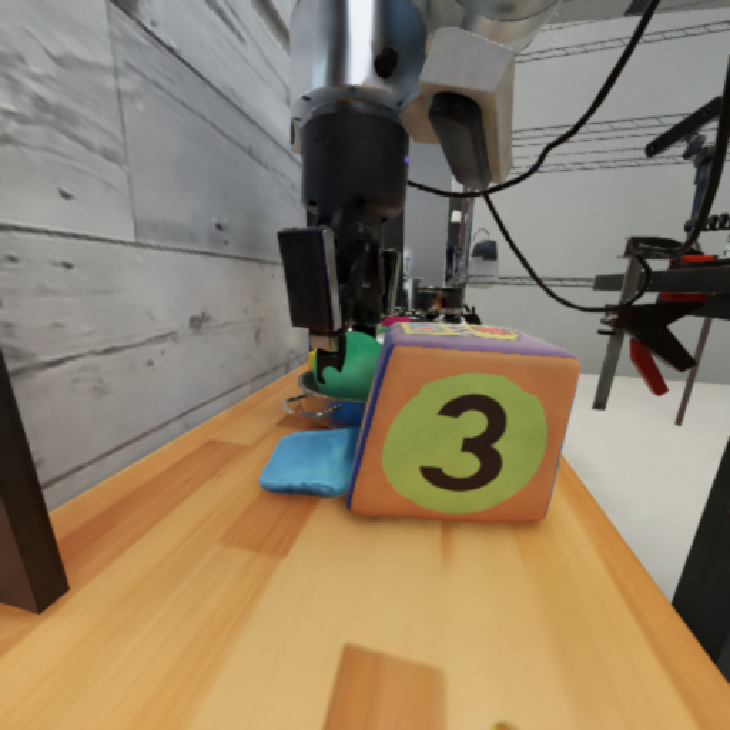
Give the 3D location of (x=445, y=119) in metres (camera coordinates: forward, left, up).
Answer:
(0.157, -0.039, 0.120)

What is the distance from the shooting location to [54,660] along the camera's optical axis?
89mm

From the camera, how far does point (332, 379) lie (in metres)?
0.232

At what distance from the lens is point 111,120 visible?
158 mm

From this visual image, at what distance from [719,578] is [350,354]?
0.545 m

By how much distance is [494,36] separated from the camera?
0.206 metres

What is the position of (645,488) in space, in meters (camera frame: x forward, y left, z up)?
(1.150, -1.001, -0.441)

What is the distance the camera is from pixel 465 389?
0.425 feet

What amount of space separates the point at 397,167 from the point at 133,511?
0.782 feet

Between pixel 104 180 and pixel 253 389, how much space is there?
18.4cm

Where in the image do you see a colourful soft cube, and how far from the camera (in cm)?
[454,444], 13.4 cm

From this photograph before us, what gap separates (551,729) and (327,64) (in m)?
0.283

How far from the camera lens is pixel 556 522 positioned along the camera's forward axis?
14.9cm

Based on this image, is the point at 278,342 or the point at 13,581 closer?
the point at 13,581

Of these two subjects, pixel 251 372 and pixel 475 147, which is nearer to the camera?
pixel 475 147

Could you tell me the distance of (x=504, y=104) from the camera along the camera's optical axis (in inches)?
6.22

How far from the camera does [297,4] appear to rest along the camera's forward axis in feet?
0.602

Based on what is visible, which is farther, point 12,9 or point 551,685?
point 12,9
